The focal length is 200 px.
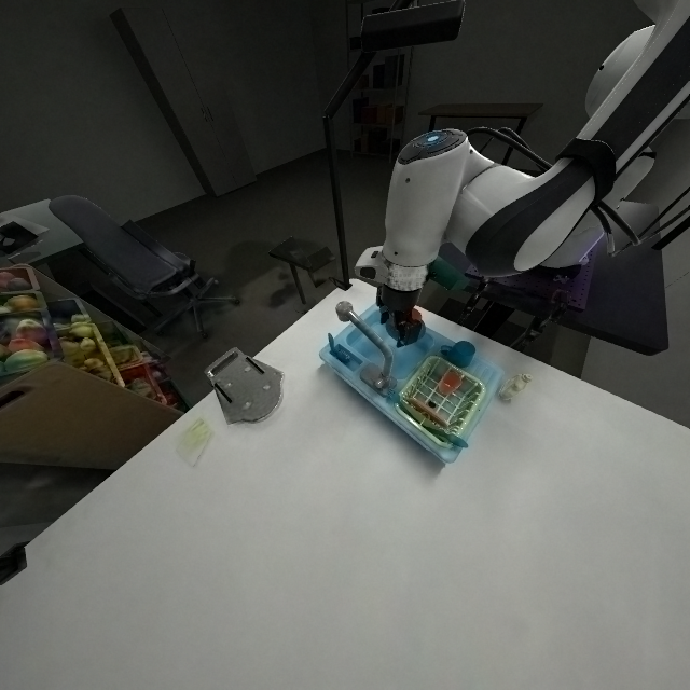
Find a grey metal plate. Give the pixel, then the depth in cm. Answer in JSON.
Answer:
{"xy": [263, 383], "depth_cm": 59.2}

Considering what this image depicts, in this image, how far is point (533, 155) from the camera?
0.233 m

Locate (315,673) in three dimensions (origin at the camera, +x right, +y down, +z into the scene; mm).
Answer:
(-47, 519, 315)

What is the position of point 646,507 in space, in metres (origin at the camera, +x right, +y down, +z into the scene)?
(0.595, 0.320, 0.394)

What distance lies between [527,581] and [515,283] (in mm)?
680

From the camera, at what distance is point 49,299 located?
3.364 feet

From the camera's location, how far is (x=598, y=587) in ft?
1.123

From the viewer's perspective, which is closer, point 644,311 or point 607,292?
point 644,311

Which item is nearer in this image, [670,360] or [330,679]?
[330,679]

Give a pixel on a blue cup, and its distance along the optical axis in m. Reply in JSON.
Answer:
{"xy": [459, 355], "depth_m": 0.458}

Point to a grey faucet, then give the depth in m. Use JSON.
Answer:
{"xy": [373, 375], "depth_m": 0.474}

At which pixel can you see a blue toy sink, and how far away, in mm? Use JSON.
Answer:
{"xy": [369, 353], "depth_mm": 602}

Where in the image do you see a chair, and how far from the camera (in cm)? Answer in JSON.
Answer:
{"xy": [114, 244], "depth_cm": 113.4}

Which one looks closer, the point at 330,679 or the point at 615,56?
the point at 330,679

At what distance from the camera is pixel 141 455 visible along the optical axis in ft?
1.710

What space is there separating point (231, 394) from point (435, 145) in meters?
0.665

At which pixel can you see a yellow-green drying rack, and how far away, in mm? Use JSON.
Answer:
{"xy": [426, 421], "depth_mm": 426}

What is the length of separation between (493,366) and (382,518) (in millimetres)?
420

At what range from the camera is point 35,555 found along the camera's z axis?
0.423 m

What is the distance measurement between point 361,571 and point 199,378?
160.0 cm

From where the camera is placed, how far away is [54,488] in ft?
2.486

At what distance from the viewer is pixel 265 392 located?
573 millimetres

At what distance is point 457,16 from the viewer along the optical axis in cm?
33.1
